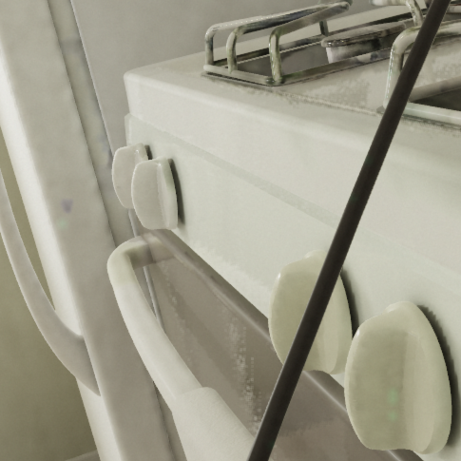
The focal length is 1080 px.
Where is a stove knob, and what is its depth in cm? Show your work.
Location: (410, 395)
Opposite edges: (397, 302), (397, 448)
Apparent size = 448 − 302 = 146 px
Physical size ≈ 5.1 cm
Depth = focal length × physical size ÷ apparent size = 1080 × 5.1 ÷ 146 = 37.7 cm
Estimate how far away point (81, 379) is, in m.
1.052
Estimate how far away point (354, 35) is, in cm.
79.0
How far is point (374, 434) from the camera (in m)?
0.370
